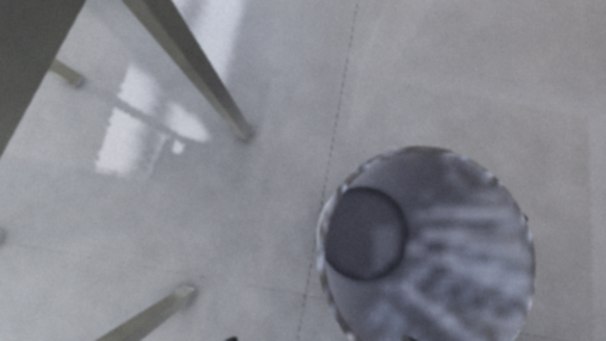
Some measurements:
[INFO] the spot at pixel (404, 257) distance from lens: 44.0 centimeters
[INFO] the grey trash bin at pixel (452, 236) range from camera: 32.9 centimeters
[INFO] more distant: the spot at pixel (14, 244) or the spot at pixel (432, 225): the spot at pixel (14, 244)
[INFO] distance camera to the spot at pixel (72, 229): 45.9 centimeters
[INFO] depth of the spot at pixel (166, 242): 45.6 centimeters
